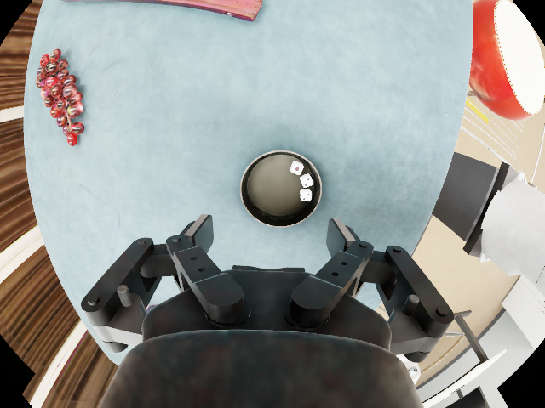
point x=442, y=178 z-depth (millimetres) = 225
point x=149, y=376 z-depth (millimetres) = 20
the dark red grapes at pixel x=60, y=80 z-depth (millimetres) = 150
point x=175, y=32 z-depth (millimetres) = 164
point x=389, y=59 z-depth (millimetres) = 173
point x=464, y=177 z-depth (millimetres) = 291
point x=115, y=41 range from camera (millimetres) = 159
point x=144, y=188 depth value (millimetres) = 235
